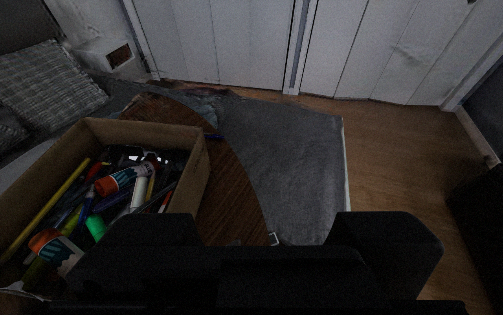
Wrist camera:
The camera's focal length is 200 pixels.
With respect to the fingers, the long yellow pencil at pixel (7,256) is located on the left.
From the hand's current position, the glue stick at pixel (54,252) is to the left.
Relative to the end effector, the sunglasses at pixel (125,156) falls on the left.
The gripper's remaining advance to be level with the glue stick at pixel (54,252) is 1.5 inches.
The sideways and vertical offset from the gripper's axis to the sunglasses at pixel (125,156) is 8.2 inches left and 0.4 inches down.
